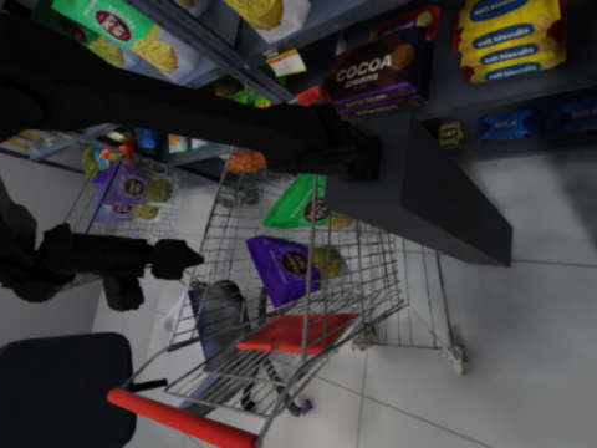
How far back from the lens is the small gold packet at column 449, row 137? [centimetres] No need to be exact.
approx. 108 centimeters
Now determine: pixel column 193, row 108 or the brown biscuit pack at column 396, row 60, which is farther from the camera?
the brown biscuit pack at column 396, row 60
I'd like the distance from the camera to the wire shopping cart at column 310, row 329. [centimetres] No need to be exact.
approx. 75 centimeters
